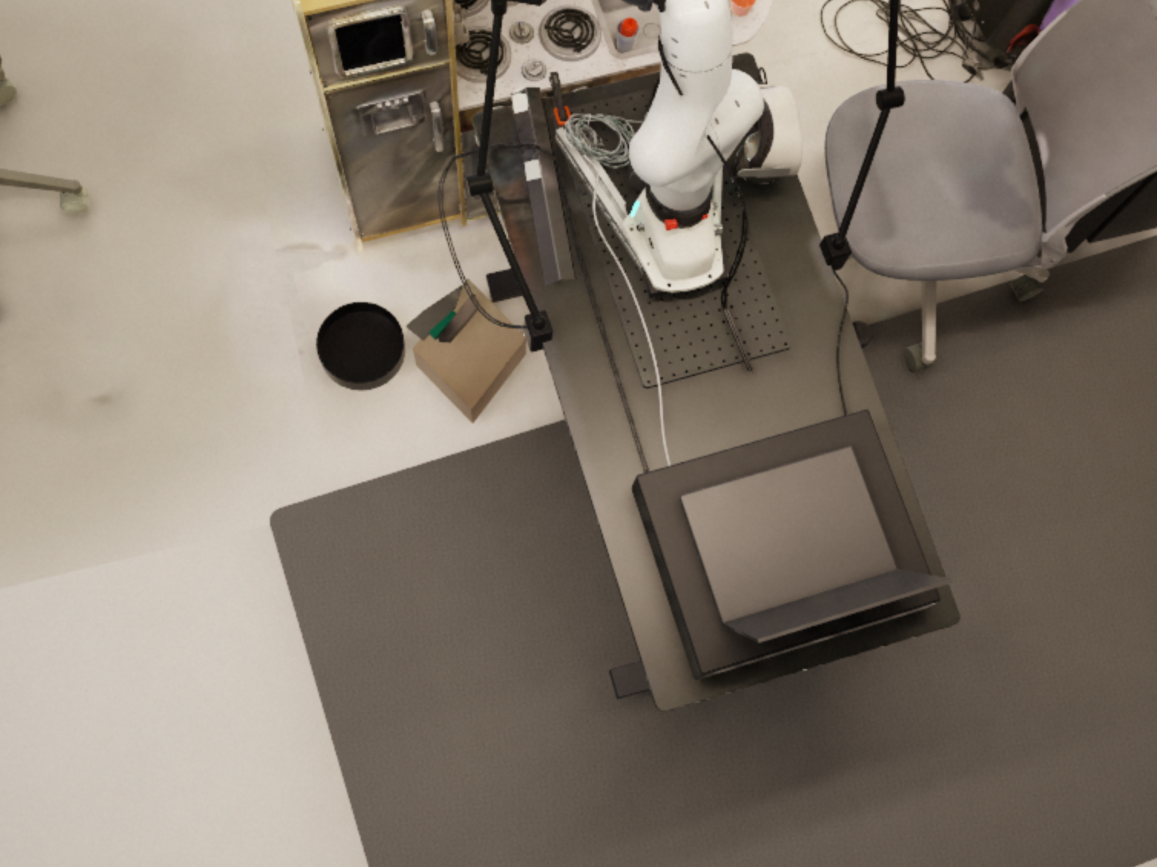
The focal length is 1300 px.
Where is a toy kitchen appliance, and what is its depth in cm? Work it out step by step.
Pixel: (339, 52)
Opposite edges: (314, 52), (446, 23)
Span in pixels = sqrt((446 - 314)**2 + (52 - 23)**2) = 135 px
Actual span ~ 25.1 cm
Depth = focal length * actual span / span in pixels = 1300 * 25.1 / 135 = 241.7 cm
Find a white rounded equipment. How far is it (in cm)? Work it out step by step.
Pixel: (787, 137)
Opposite edges: (767, 177), (788, 87)
Span in pixels = sqrt((788 - 767)**2 + (177 - 87)**2) = 92 px
Actual span ~ 17.8 cm
Depth = focal length * actual span / span in pixels = 1300 * 17.8 / 92 = 251.5 cm
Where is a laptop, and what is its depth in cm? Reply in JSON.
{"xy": [786, 567], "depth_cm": 227.4}
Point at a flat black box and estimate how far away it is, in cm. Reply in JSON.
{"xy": [718, 654], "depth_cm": 224.1}
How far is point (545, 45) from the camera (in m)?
2.795
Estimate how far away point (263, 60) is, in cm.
338.2
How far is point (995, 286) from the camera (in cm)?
333.2
